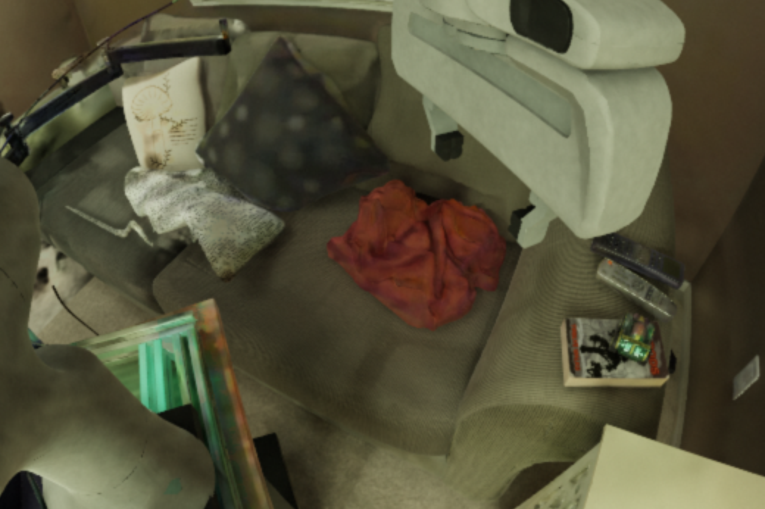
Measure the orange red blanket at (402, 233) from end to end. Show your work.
Real size ≈ 35.2 cm
Endpoints: (358, 200), (475, 289)
Size in pixels = √((475 − 358)² + (289 − 200)²) = 147 px
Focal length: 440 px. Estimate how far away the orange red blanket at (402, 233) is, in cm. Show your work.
Depth = focal length × real size / size in pixels = 440 × 35.2 / 147 = 105.4 cm
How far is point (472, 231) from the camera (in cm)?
102.6
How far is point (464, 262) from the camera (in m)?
1.011
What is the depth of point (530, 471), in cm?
107.8
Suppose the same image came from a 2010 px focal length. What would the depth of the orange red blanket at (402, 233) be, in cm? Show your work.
Depth = focal length × real size / size in pixels = 2010 × 35.2 / 147 = 481.3 cm
